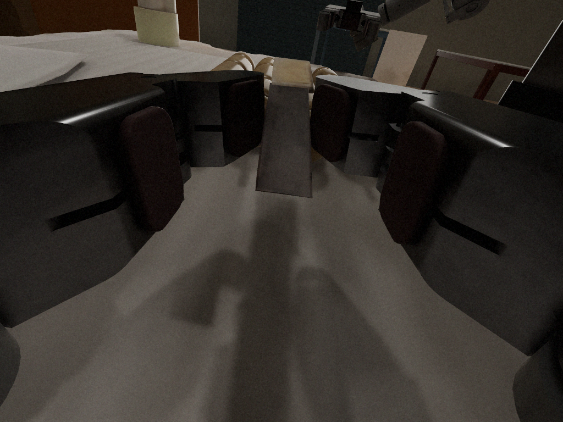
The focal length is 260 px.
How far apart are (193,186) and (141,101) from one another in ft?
0.425

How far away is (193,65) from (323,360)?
59.5cm

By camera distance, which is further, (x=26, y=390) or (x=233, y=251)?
(x=233, y=251)

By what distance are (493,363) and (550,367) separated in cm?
9.9

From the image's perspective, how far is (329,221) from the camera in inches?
6.99

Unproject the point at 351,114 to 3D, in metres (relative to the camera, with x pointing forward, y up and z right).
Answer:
(0.100, 0.037, 0.027)

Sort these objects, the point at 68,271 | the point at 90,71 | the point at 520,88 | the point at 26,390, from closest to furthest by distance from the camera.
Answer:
the point at 68,271
the point at 26,390
the point at 520,88
the point at 90,71

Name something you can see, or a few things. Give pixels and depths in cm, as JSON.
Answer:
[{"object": "flat grey utensil", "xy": [283, 111], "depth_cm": 13.1}]

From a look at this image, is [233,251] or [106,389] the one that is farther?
[233,251]

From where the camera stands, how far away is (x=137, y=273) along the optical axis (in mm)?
122

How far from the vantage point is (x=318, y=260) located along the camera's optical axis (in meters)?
0.147

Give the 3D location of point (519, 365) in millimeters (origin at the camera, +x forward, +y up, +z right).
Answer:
(115, -69, 106)

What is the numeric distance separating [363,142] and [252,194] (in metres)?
0.104

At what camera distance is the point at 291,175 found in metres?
0.095

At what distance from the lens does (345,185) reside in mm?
222

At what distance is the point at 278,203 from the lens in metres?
0.185

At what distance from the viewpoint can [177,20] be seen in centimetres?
68.1

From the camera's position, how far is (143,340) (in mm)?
99
